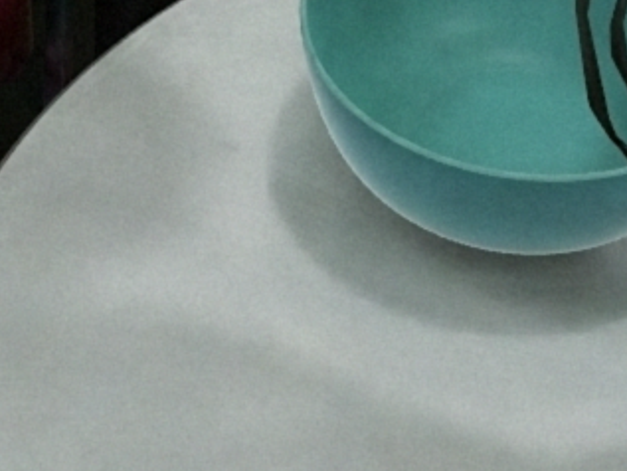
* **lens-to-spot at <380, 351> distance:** 106 centimeters
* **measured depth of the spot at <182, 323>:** 106 centimeters
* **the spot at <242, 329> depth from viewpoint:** 106 centimeters
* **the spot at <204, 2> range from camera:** 118 centimeters
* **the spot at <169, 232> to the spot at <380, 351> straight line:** 9 centimeters
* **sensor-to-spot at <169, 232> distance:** 109 centimeters
